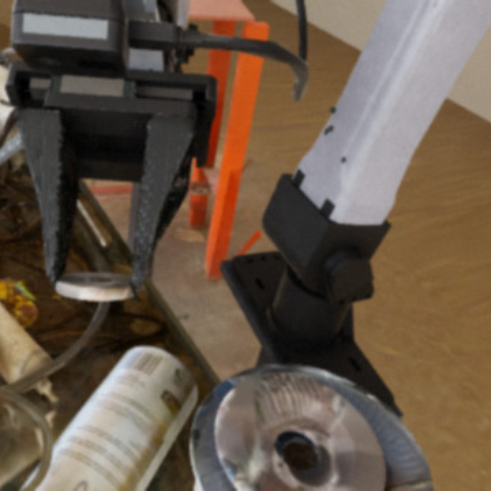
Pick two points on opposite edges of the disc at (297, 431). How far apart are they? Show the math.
Physical size ≈ 7.8 cm
Edges: (215, 431), (373, 431)
Apparent size = 373 - 215 = 158 px
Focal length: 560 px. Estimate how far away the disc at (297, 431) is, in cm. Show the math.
Depth = focal length * physical size / apparent size = 560 * 7.8 / 158 = 27.6 cm
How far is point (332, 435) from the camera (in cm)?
27.4
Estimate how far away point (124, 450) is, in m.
0.35
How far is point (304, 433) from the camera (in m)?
0.28
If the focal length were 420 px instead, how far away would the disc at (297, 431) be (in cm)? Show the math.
Depth = focal length * physical size / apparent size = 420 * 7.8 / 158 = 20.7 cm
